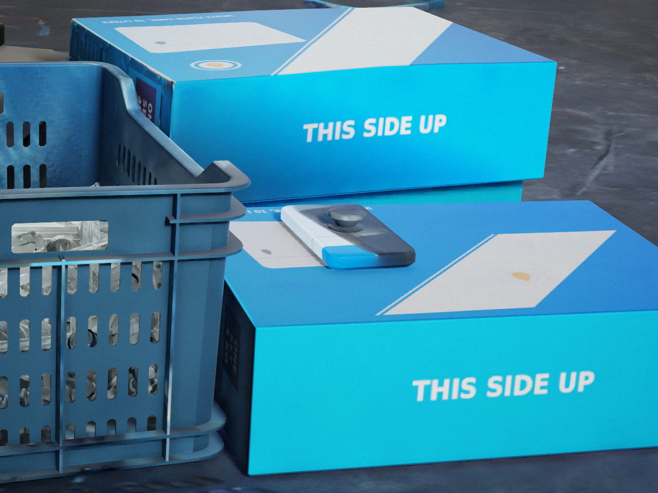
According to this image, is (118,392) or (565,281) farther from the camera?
(565,281)

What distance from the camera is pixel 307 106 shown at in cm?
169.8

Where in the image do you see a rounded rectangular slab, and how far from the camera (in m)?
[330, 229], 1.567 m

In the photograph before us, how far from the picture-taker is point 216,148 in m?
1.663

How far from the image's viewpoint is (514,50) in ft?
6.158

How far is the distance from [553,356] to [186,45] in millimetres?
616

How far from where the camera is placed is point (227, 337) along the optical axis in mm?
1450

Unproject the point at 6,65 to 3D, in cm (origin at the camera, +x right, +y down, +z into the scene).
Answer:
(-35.7, -20.0, 172.5)

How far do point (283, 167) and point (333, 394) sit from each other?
39.3 centimetres

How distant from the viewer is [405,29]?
1.960 metres

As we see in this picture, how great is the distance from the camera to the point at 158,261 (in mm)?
1586

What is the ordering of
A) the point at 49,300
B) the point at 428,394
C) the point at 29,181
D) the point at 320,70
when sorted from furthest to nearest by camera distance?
1. the point at 29,181
2. the point at 320,70
3. the point at 428,394
4. the point at 49,300

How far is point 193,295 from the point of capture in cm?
137.1

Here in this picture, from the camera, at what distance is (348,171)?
5.742ft

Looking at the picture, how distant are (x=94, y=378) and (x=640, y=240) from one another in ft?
2.008

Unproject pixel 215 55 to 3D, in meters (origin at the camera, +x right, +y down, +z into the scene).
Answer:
(-0.128, -0.216, 1.754)

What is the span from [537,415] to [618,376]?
0.087 m
